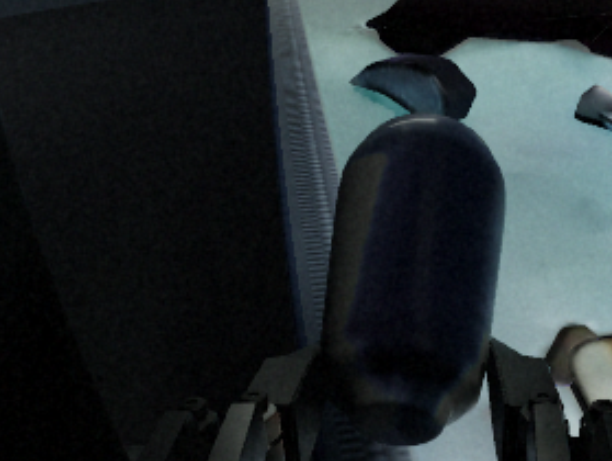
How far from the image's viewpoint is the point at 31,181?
6.284 ft

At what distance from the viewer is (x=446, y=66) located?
0.462 m

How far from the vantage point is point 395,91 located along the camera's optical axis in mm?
487

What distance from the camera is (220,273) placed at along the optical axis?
5.007 feet

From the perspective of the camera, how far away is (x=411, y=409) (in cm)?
15.7

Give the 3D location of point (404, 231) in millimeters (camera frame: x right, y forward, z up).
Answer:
(28, 181, 0)

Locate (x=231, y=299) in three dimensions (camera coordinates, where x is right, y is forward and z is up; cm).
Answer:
(-16.9, 145.2, -15.2)

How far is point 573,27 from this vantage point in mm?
626

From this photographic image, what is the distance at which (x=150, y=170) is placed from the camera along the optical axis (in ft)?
6.292

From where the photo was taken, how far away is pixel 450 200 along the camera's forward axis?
190 millimetres
